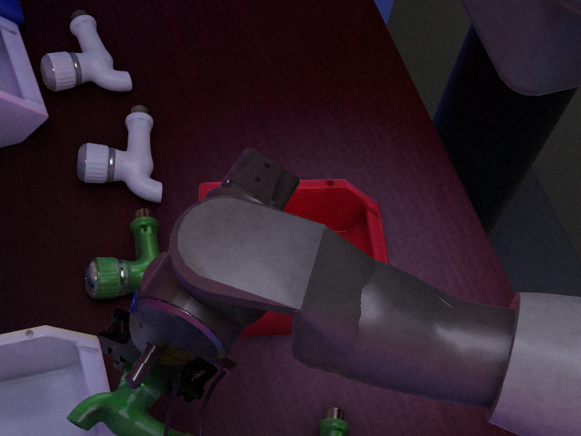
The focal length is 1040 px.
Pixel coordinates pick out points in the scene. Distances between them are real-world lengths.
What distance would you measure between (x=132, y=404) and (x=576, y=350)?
15.55 inches

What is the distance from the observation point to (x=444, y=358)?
557 mm

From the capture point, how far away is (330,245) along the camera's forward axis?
553 millimetres

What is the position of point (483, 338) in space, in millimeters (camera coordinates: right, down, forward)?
(104, 65, 555)

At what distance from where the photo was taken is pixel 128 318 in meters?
0.78

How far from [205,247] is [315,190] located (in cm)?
44.1

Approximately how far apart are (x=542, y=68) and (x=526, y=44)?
2.9 cm

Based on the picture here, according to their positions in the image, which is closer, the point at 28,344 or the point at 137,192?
the point at 28,344

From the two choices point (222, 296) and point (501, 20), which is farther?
point (501, 20)

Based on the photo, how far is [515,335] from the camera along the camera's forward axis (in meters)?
0.55

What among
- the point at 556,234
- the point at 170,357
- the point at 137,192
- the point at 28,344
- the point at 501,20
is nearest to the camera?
the point at 170,357

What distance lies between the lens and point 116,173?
101.8cm

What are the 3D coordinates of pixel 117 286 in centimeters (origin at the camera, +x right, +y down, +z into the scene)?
(-15.9, 6.3, 95.3)

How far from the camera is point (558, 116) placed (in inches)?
43.16

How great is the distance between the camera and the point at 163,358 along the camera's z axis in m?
0.68

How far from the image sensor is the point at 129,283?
3.146 ft

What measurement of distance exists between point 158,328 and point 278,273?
9.4cm
